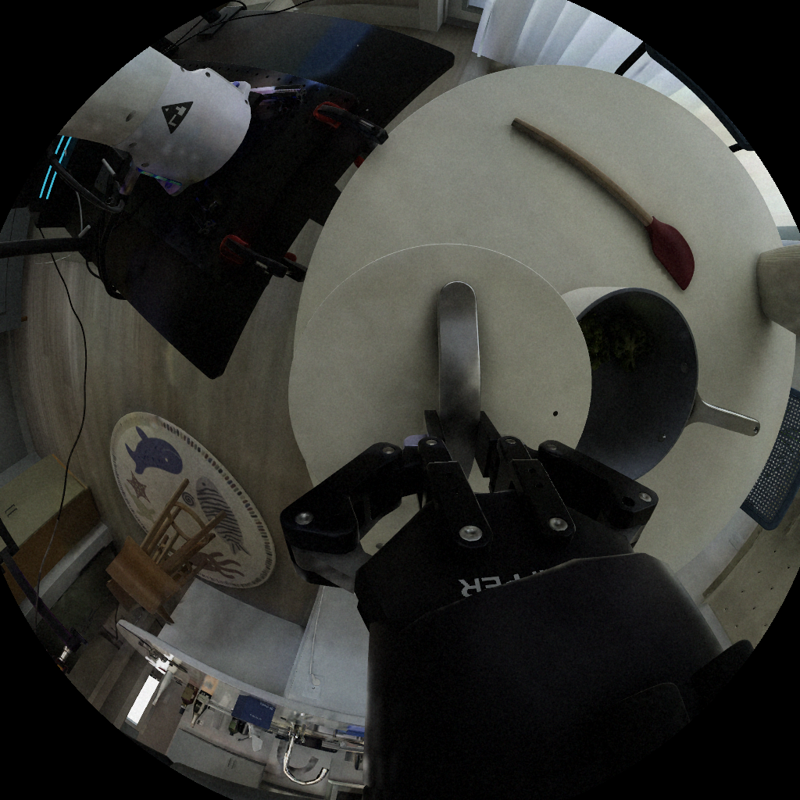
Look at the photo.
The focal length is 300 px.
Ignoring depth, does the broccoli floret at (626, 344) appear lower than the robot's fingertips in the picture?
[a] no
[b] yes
a
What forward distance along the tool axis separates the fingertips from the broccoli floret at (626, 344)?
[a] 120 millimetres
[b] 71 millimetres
a
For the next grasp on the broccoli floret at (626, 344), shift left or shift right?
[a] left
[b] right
b
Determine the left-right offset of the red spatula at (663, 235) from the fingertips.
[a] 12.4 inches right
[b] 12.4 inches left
a
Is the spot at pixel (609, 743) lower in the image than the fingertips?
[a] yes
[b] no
a
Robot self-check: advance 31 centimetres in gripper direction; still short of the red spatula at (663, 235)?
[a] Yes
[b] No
b
